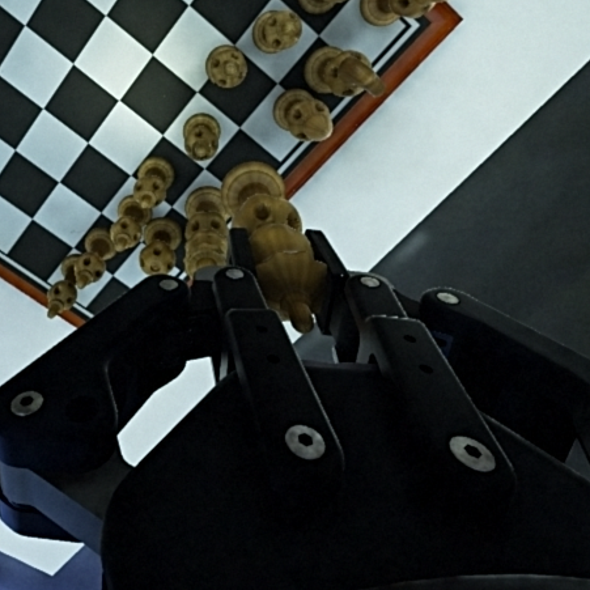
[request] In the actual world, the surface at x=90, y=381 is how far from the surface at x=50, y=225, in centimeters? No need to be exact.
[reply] 27
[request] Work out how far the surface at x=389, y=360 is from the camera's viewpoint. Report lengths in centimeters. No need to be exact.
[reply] 10
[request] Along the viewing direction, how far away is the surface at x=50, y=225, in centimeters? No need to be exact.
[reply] 29
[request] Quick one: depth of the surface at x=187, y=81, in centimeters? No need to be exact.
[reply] 26
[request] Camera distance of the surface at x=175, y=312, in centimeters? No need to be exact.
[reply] 11
